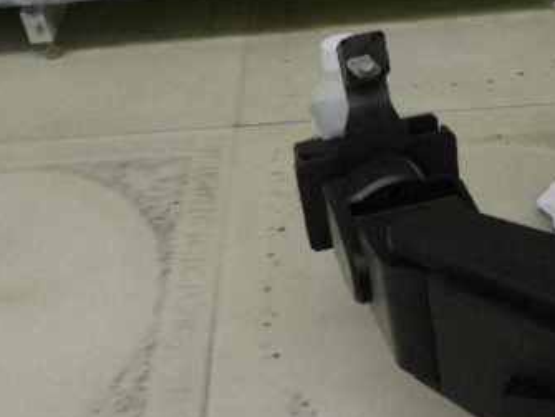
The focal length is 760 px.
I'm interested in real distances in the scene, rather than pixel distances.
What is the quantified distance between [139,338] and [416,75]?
472 mm

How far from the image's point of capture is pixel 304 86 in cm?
93.7

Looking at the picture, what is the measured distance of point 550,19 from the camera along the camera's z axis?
0.985 metres

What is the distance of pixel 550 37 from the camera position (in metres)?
0.956

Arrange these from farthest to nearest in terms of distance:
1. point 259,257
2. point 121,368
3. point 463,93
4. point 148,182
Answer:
point 463,93 → point 148,182 → point 259,257 → point 121,368

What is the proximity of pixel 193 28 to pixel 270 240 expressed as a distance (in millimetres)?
437

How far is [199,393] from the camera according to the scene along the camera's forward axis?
630 millimetres

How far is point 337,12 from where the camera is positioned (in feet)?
3.464

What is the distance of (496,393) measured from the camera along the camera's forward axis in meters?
0.305

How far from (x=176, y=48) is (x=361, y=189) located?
0.654 m

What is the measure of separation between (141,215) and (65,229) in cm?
8.3

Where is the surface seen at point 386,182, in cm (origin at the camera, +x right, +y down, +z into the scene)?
(6.2, -1.4, 43.9)

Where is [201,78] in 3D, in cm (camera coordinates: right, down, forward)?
(-9.8, -16.5, 97.6)

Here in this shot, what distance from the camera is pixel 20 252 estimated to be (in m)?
0.777

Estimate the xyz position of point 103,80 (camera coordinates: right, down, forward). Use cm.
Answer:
(-22.9, -16.8, 99.9)

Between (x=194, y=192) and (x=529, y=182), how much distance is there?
13.44 inches

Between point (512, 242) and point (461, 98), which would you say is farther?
point (461, 98)

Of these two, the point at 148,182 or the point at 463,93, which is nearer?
the point at 148,182

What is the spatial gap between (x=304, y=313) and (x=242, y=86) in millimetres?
371

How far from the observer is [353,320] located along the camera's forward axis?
0.670 m

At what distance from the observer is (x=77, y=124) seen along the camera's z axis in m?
0.932

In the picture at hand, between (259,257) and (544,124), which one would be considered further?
(544,124)

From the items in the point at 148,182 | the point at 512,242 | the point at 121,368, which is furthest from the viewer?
the point at 148,182
